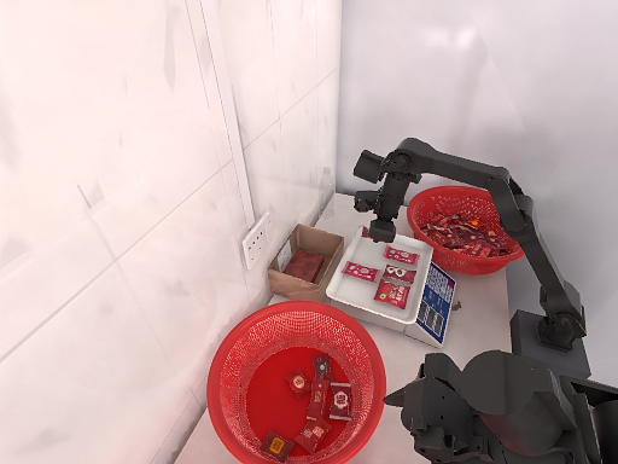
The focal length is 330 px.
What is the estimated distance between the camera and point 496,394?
0.260m

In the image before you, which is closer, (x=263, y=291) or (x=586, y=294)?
(x=263, y=291)

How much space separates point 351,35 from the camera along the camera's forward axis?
1.036 meters

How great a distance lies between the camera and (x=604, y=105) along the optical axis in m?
0.879

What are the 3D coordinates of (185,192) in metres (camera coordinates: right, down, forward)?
(-0.196, -0.062, 0.525)

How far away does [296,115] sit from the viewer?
863 mm

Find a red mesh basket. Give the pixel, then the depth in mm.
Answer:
[246,392], 726 mm

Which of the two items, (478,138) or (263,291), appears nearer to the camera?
(263,291)

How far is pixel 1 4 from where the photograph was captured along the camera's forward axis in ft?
0.879

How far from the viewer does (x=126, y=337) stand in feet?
1.559

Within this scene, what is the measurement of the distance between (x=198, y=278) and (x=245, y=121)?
31.3cm

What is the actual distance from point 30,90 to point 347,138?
105.8 cm

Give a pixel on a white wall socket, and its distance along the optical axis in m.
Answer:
[257, 248], 0.777 m

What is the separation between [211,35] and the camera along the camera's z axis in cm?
50.0

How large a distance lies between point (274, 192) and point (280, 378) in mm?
442

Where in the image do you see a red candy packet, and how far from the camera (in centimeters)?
(314, 406), 68.6 centimeters

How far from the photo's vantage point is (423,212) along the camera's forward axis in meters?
1.135

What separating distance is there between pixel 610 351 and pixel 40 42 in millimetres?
1930

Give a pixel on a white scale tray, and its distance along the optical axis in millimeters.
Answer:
(360, 251), 946 millimeters

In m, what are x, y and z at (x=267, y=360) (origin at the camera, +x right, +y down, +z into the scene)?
(-0.098, 0.303, 0.781)

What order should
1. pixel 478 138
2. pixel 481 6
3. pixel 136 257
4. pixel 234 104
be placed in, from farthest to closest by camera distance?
pixel 478 138 > pixel 481 6 > pixel 234 104 > pixel 136 257
